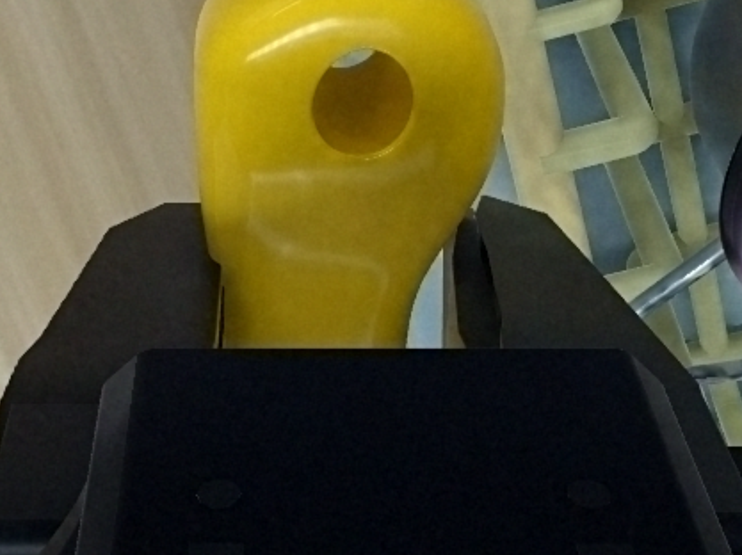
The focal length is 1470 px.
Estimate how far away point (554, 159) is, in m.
0.20
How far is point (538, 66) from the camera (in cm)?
19.9
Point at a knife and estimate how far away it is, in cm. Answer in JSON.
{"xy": [372, 171], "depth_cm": 12.3}
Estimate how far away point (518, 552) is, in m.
0.06
